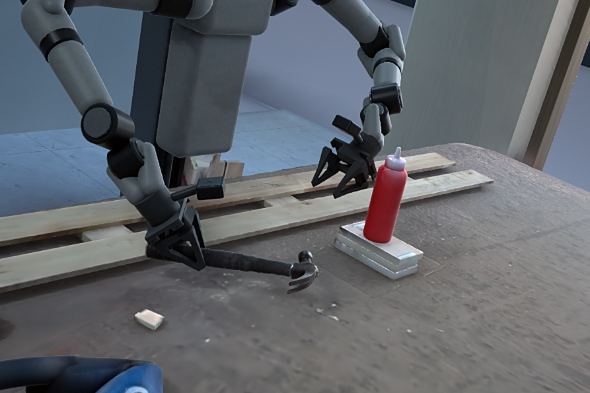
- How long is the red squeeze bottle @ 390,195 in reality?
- 15 cm
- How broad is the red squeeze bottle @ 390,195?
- 6 cm
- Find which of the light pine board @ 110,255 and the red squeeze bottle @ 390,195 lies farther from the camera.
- the red squeeze bottle
